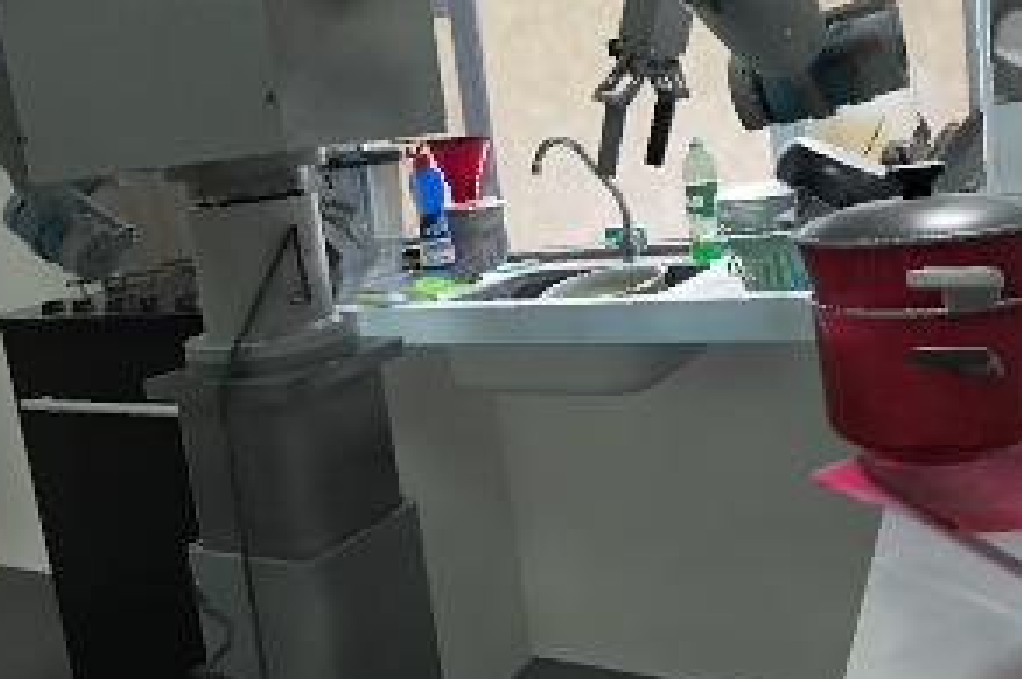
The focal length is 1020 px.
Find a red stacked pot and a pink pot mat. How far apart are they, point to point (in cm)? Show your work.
Red stacked pot: pixel (978, 386), depth ≈ 66.3 cm
Pink pot mat: pixel (1013, 491), depth ≈ 63.7 cm
Gap in the image plane ≈ 6.4 cm
Depth gap = 66.3 - 63.7 = 2.6 cm
Total distance = sqrt(gap in the image plane^2 + depth gap^2) = sqrt(6.4^2 + 2.6^2) = 6.9 cm
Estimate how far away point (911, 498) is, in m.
0.650
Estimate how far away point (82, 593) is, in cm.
210.2
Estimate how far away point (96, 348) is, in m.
1.929
